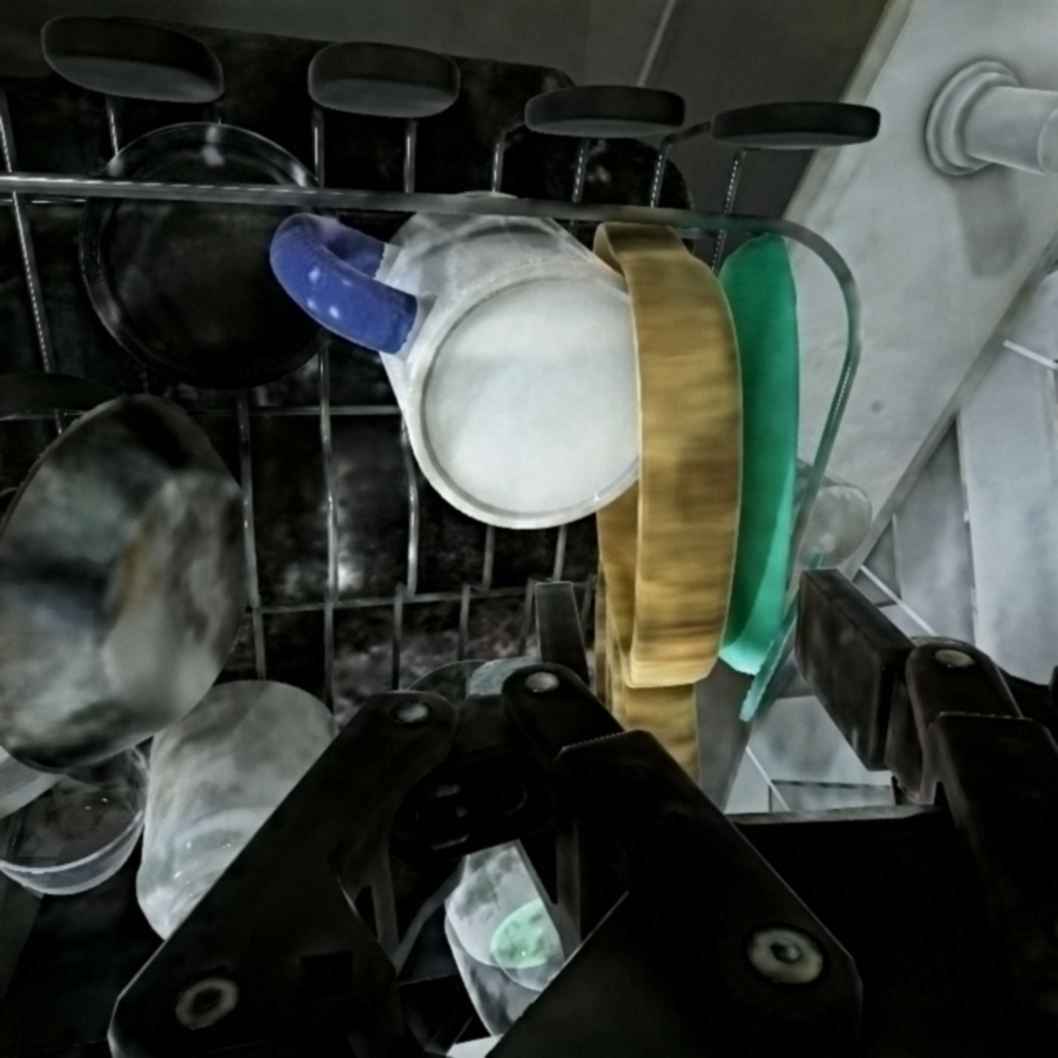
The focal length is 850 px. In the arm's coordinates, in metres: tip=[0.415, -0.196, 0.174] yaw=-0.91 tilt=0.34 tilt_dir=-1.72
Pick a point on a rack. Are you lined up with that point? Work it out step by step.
Rack: at (407, 86)
Going straight down, the gripper lands at: (548, 424)
Offset right in the picture ≈ -0.029 m
Offset up in the picture ≈ 0.088 m
Picture right, in the arm's axes = (cos(yaw), sin(yaw)) = (cos(-0.91), sin(-0.91)) = (0.614, -0.790)
Picture up, in the arm's axes = (-sin(yaw), cos(yaw)) = (0.790, 0.614)
Move = offset right × picture right + offset up × picture up = -0.029 × (0.614, -0.790) + 0.088 × (0.790, 0.614) = (0.052, 0.077) m
Target = tip + move = (0.415, -0.196) + (0.052, 0.077) = (0.467, -0.119) m
Distance to move = √(0.052² + 0.077²) = 0.093 m
Lined up (within 0.02 m)? 0.093 ≥ 0.02, so no
